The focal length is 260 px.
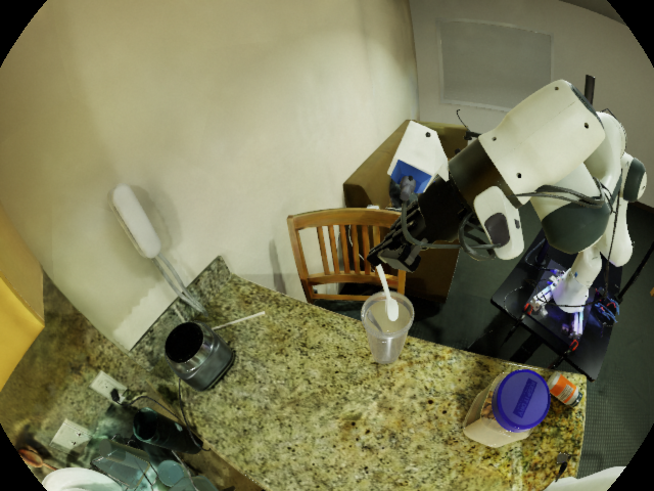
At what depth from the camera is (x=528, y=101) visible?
16.1cm

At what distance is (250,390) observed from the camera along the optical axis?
55.5cm

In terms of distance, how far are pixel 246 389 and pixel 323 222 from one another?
2.181 feet

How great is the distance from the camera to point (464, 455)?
13.79 inches

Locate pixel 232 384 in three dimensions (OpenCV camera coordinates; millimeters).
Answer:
(-247, 361, 571)

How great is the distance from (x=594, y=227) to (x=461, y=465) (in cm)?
49.8

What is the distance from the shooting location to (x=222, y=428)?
1.562 ft

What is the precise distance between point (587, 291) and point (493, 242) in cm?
89.4

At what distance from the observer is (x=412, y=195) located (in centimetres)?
180.4

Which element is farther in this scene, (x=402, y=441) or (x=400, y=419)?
(x=400, y=419)

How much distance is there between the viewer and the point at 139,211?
1.637 ft

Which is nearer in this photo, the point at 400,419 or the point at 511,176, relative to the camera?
the point at 511,176

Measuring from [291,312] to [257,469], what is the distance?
17.62 inches

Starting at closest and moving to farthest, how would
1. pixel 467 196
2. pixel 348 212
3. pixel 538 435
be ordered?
pixel 467 196 → pixel 538 435 → pixel 348 212

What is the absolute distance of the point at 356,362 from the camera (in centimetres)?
58.1

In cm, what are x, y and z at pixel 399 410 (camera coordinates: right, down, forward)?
(15.8, 36.3, 46.8)

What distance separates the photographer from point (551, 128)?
145mm
